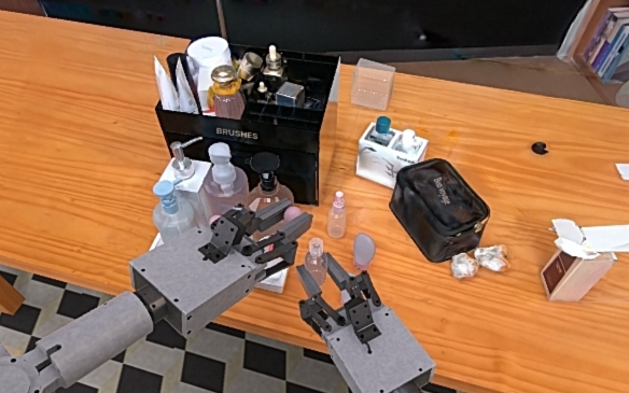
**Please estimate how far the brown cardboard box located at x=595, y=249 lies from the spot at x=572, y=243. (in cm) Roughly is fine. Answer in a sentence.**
The distance from the brown cardboard box located at x=595, y=249 to the spot at x=572, y=243 is 4 cm.

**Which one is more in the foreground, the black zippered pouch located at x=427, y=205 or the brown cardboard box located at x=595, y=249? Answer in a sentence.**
Of the brown cardboard box located at x=595, y=249 and the black zippered pouch located at x=427, y=205, the one nearer the lens is the brown cardboard box.

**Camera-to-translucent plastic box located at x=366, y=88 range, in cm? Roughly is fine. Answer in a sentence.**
Looking through the camera, the translucent plastic box located at x=366, y=88 is about 108 cm away.

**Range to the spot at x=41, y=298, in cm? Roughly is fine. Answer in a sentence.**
The spot at x=41, y=298 sits 158 cm from the camera.

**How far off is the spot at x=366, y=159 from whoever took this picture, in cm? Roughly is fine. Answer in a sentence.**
The distance between the lens and the spot at x=366, y=159 is 92 cm.

